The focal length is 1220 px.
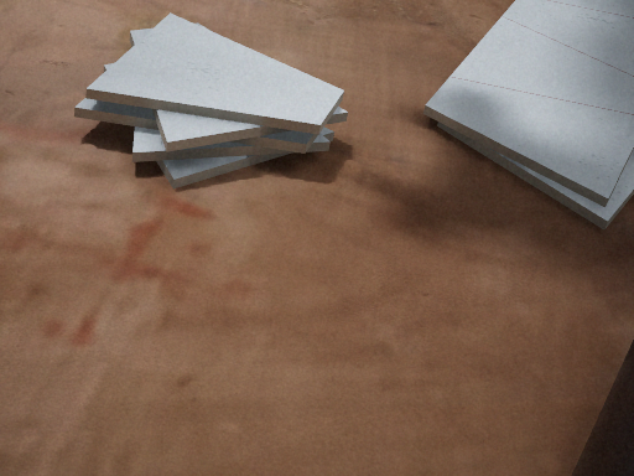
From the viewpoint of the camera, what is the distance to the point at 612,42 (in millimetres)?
838

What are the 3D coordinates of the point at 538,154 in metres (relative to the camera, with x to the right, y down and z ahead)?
(0.126, -0.048, 0.694)

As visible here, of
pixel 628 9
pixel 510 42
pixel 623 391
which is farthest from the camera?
pixel 628 9

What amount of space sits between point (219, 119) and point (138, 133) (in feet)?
0.144

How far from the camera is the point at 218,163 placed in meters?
0.646

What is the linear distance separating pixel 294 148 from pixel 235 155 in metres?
0.031

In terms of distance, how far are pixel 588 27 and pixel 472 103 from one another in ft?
0.553

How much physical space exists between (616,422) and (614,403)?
15 millimetres

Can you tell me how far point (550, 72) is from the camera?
2.573 feet

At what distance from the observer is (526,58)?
79.6 cm

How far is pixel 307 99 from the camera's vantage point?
2.185 ft

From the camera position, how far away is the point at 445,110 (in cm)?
71.9

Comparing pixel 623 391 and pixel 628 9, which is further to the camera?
pixel 628 9

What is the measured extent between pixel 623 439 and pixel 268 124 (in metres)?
0.263

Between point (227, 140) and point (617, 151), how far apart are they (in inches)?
9.19

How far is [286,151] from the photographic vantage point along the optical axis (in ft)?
2.175

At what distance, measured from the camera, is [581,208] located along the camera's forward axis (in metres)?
0.668

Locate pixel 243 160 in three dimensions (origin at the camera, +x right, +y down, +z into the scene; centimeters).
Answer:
(-4.0, -4.2, 65.4)

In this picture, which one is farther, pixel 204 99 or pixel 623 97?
pixel 623 97

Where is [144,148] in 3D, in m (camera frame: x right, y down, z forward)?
(-0.090, -0.047, 0.634)

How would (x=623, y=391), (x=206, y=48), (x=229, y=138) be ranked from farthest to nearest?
(x=206, y=48)
(x=229, y=138)
(x=623, y=391)

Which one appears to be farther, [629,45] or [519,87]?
[629,45]

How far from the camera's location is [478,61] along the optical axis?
30.77 inches
